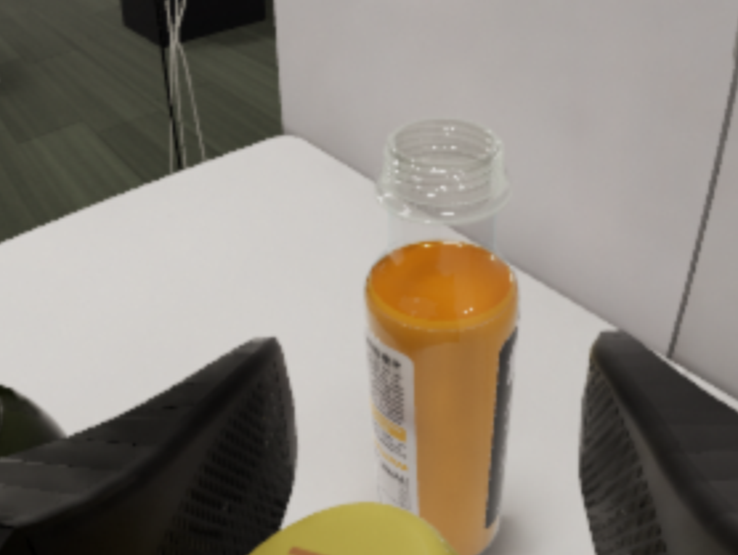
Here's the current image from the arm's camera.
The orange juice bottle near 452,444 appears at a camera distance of 26.0 cm.
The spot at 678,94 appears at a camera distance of 33.1 cm.
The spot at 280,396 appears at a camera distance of 10.6 cm.
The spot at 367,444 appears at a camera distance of 36.9 cm.
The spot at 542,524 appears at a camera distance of 32.4 cm.
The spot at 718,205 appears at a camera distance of 34.1 cm.
